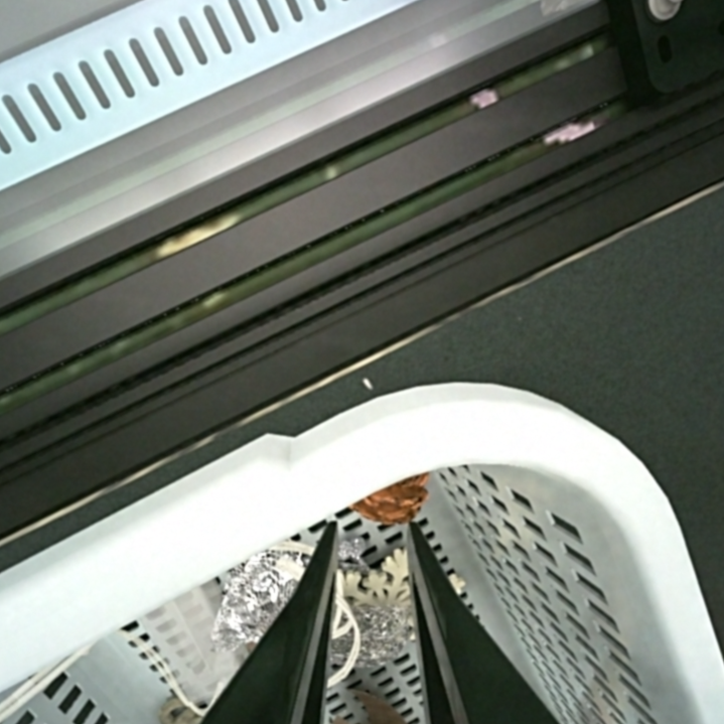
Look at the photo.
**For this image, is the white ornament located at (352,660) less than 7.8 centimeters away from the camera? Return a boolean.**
false

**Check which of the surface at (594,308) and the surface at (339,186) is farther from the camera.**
the surface at (594,308)

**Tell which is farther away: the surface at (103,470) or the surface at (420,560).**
the surface at (103,470)

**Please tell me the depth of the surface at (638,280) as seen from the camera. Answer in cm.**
about 16.3 centimeters

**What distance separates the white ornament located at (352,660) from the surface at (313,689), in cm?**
about 4.8 centimeters

